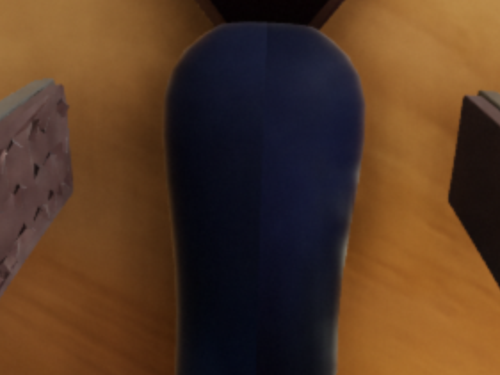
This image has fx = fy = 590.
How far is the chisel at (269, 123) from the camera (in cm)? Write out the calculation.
Actual size ≈ 3.1 cm
Endpoints: (161, 123), (364, 123)
Size in pixels = 364 - 161 = 203 px
Distance = focal length · actual size / size in pixels = 590 · 3.1 / 203 = 9.0 cm
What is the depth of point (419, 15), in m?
0.108
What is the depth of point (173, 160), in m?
0.089
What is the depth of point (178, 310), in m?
0.097
